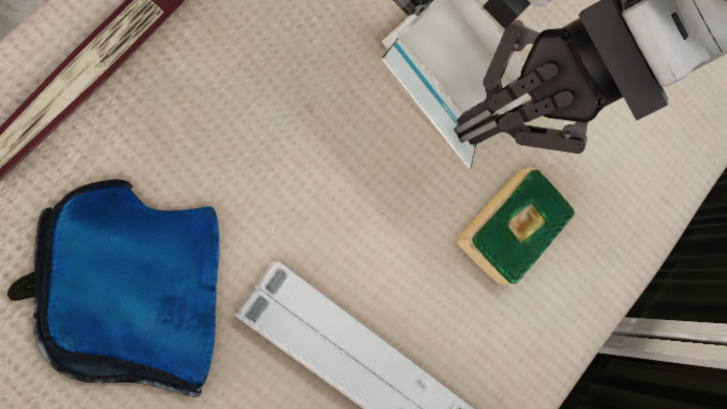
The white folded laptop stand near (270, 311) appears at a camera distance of 77 cm.
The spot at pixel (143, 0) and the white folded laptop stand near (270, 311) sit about 29 cm from each other.
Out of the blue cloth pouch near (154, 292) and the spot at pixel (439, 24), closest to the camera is the blue cloth pouch near (154, 292).
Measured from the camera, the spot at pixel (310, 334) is 79 cm away.
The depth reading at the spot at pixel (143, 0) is 75 cm.
